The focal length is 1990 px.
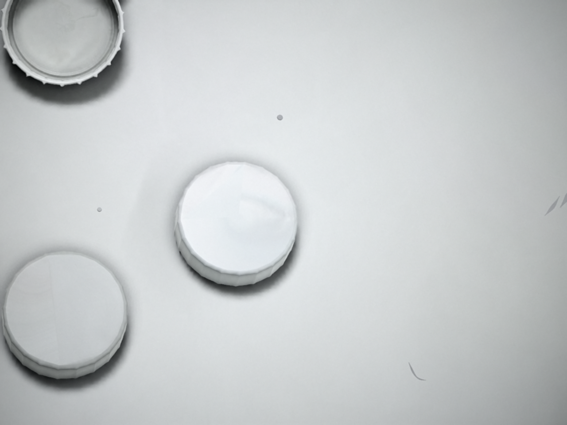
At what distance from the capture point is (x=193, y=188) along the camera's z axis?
647 mm

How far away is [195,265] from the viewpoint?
0.646m

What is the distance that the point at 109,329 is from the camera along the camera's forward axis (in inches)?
24.69

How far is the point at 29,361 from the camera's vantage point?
0.624 meters

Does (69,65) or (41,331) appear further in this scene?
(69,65)

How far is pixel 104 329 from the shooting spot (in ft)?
2.057

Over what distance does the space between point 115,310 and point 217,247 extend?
3.9 centimetres

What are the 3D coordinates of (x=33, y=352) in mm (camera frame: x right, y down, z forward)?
(-78, 44, 621)

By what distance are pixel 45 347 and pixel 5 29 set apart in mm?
109

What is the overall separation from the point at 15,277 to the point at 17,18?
0.300 ft

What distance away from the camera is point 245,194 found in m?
0.649

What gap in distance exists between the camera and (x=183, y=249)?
0.647m

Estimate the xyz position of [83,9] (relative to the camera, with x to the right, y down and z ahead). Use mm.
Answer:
(-67, -68, 664)

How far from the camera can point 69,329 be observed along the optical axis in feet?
2.052

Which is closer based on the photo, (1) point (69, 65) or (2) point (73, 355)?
(2) point (73, 355)
